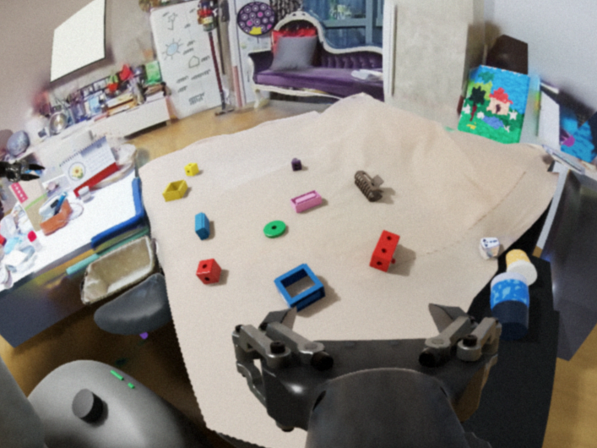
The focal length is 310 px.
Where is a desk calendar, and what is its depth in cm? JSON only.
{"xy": [100, 166], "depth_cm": 107.2}
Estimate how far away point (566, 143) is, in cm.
75.0
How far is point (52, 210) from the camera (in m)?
0.86
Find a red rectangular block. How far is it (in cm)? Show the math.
Location: (383, 258)
Endpoints: (379, 270), (393, 233)
Span in pixels = √((393 - 379)² + (270 - 233)²) = 40 px
Real span ≈ 7.6 cm
Depth = focal length × real span / span in pixels = 310 × 7.6 / 40 = 58.9 cm
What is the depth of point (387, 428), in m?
0.06
